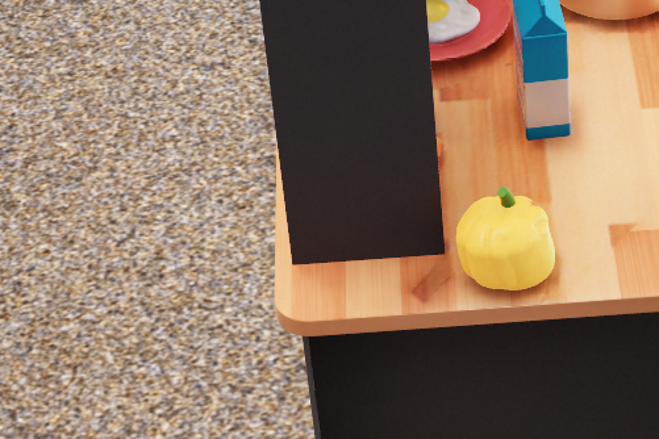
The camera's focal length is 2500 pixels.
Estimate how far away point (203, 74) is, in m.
2.432
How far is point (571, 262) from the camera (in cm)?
135.9
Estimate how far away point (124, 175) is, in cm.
231.5
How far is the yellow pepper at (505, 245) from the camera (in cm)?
132.8
